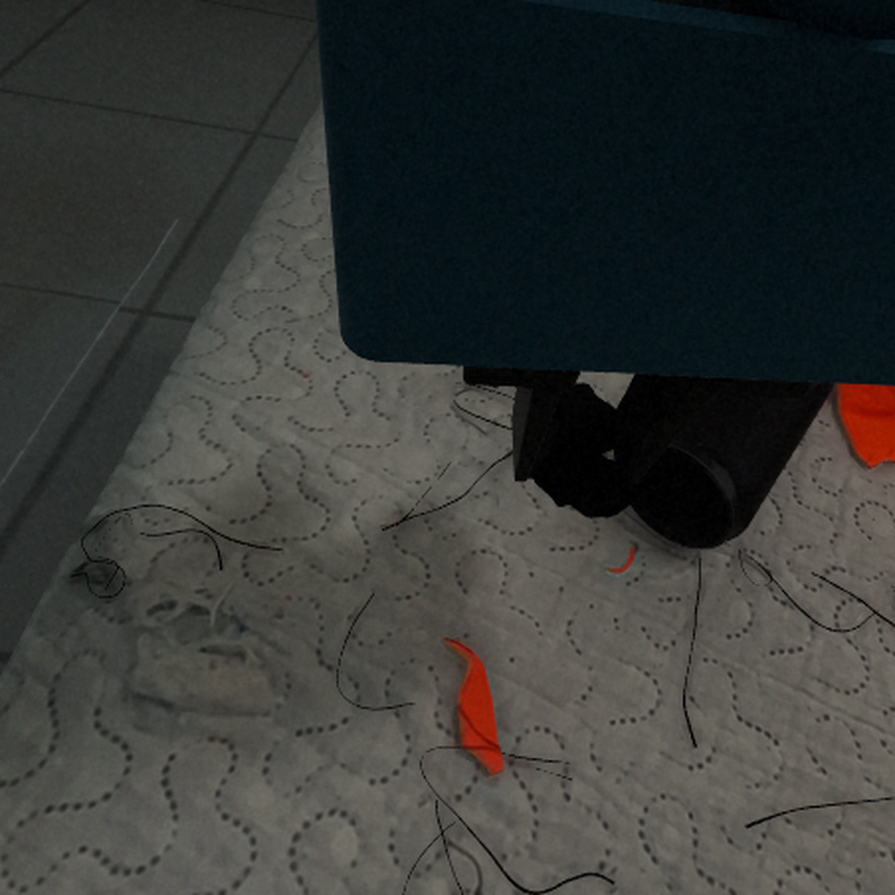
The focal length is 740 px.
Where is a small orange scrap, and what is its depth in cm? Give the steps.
Pixel: (482, 729)
Edge pixels: (461, 641), (487, 770)
Apparent size = √((487 − 461)² + (770 − 641)²) = 132 px
Real size ≈ 4.2 cm
Distance = focal length × real size ÷ apparent size = 740 × 4.2 ÷ 132 = 23.5 cm
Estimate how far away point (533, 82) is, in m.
0.10
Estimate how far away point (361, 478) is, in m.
0.31
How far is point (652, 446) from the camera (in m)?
0.22
